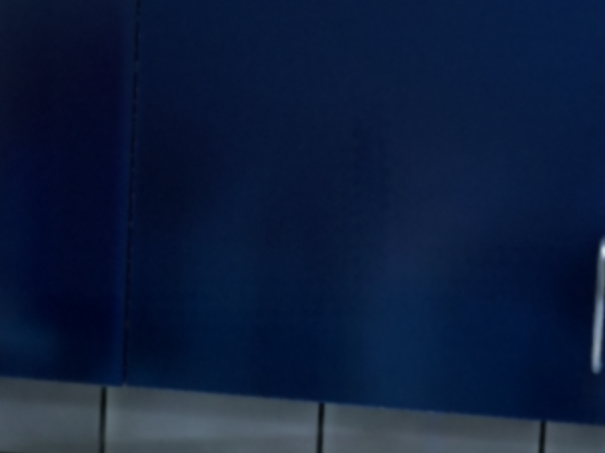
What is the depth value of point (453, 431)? 11.3 feet.
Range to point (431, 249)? 10.0 feet.
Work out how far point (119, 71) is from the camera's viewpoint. 10.0 feet.
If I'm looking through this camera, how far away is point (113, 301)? 10.1 feet.
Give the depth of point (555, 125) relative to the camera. 9.9 feet.
